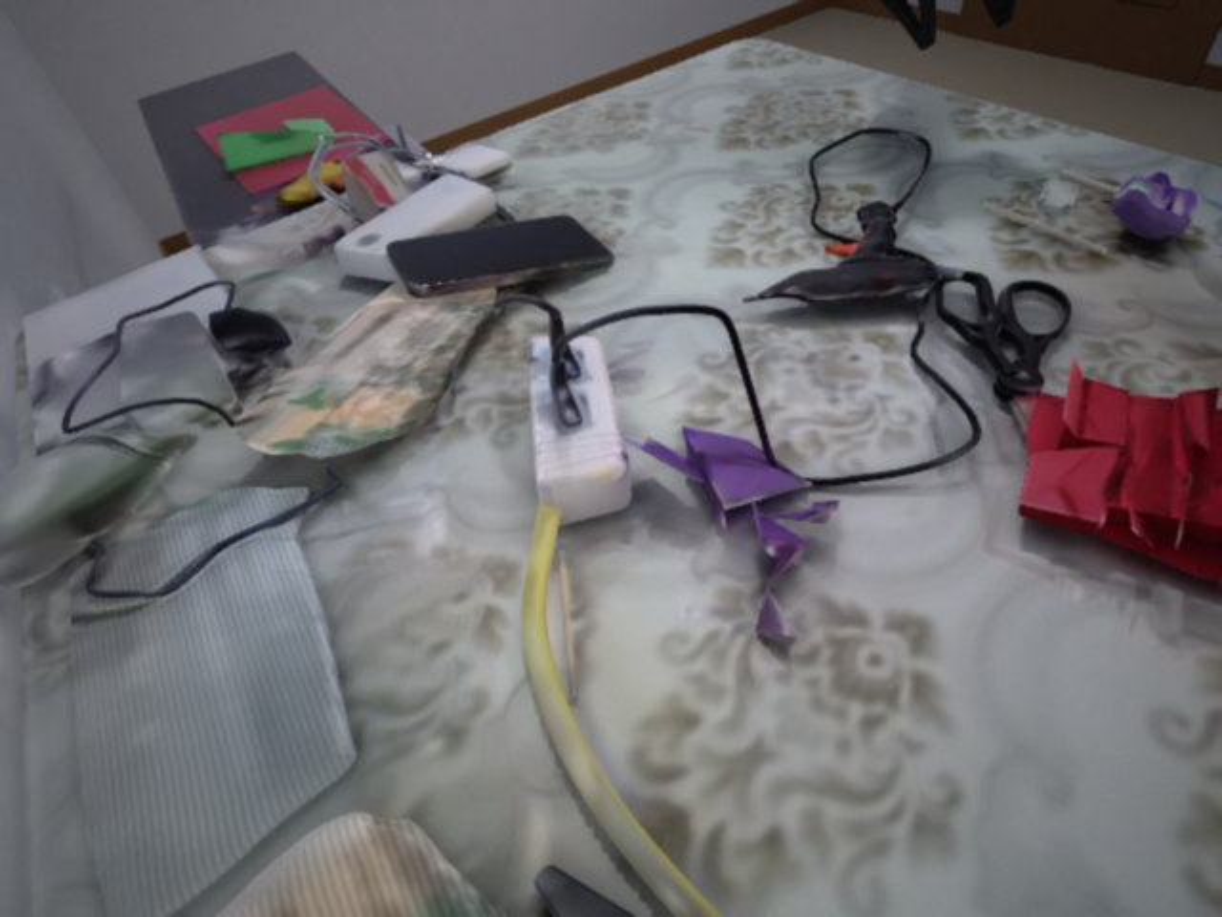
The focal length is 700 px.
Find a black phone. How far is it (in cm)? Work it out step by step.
Location: (522, 247)
Endpoints: (395, 271), (597, 239)
Size in the image = sqrt((597 - 395)**2 + (271 - 239)**2) = 205 px
Real size ~ 17.2 cm
Depth = focal length * real size / size in the image = 700 * 17.2 / 205 = 58.7 cm
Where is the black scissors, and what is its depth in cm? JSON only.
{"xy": [1001, 316], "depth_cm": 46.7}
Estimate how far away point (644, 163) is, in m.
0.709
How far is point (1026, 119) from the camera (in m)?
0.668
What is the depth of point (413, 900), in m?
0.260
